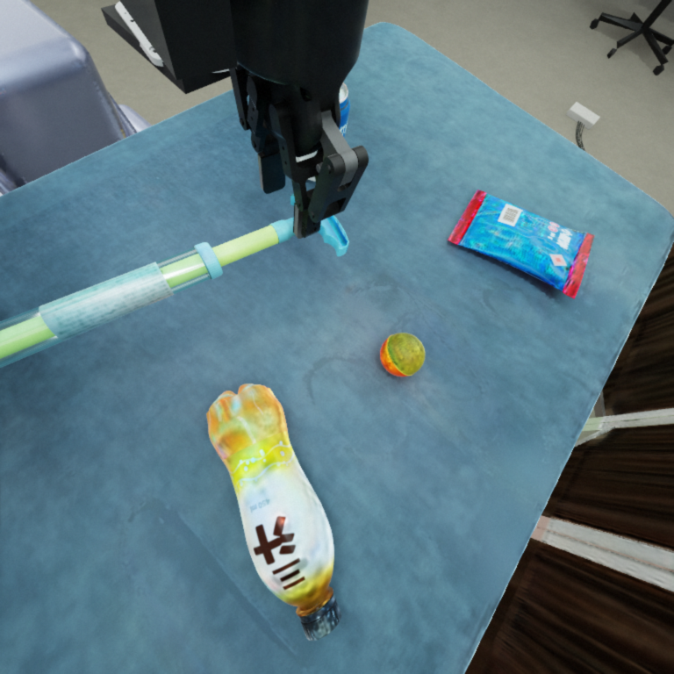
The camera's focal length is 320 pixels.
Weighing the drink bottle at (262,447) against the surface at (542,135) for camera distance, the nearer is the drink bottle at (262,447).
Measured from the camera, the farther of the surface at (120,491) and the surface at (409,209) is the surface at (409,209).
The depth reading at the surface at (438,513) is 326 millimetres.
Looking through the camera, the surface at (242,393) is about 281 millimetres away.
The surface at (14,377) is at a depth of 313 millimetres.
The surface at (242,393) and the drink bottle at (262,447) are 49 millimetres apart.
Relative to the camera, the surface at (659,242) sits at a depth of 535 millimetres.
